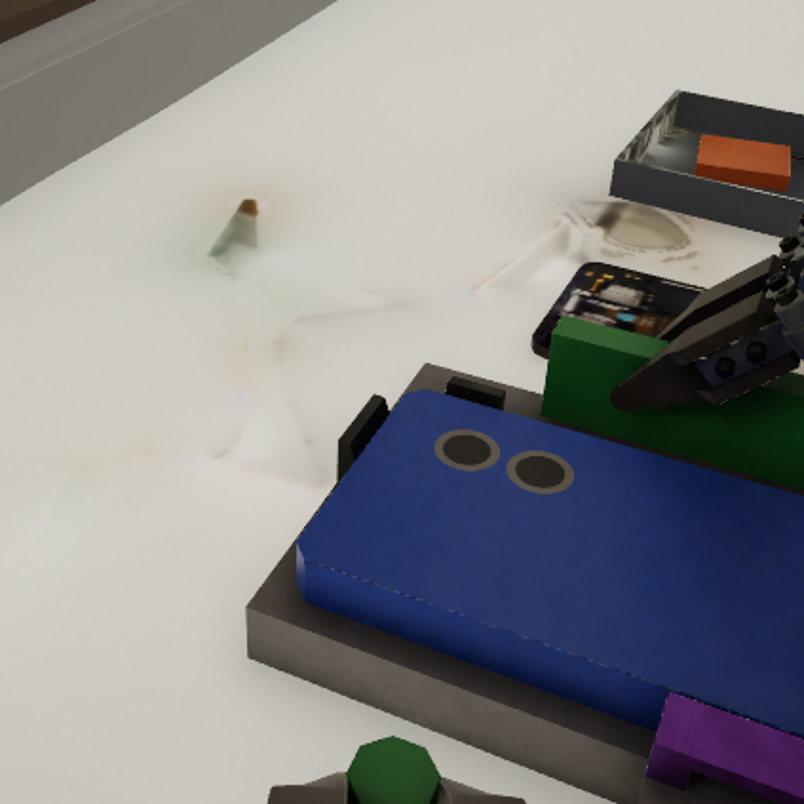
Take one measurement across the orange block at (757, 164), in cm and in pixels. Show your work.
True size ~ 4.4 cm
Opposite edges: (697, 155), (790, 169)
Size in the image = sqrt((790 - 697)**2 + (169 - 155)**2) = 94 px
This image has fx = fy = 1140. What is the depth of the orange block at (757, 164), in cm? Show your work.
Depth = focal length * true size / size in the image = 1140 * 4.4 / 94 = 53.4 cm
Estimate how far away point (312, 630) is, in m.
0.296
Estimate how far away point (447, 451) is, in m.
0.332
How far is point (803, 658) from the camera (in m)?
0.269
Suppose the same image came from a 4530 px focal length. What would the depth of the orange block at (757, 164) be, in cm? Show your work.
Depth = focal length * true size / size in the image = 4530 * 4.4 / 94 = 212.0 cm
